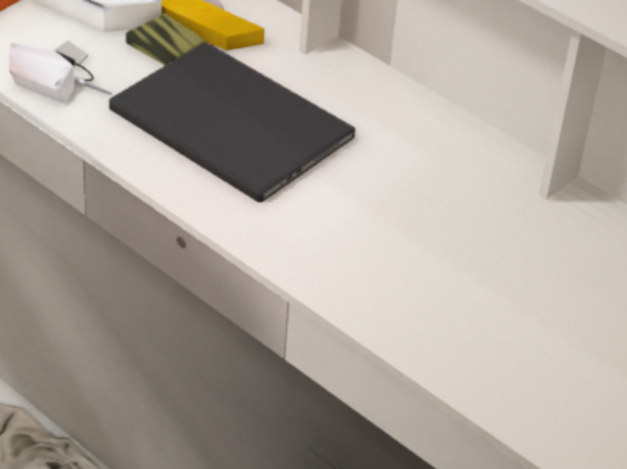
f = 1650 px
Q: Please verify whether the lens is less than 7 meters from the yellow pack at pixel (225, 26). Write 1 for yes and 0 for no.
A: 1
Q: The point at (592, 0) to the yellow pack at pixel (225, 26), how far, in m?
A: 0.71 meters
Q: What is the Euclidean distance between the point at (554, 103) and the point at (206, 3), in m?
A: 0.66 meters
Q: The point at (535, 144) — depth, in m?
A: 2.68 meters
Q: What distance is there between the point at (169, 233) and the point at (28, 163), in m?
A: 0.35 meters
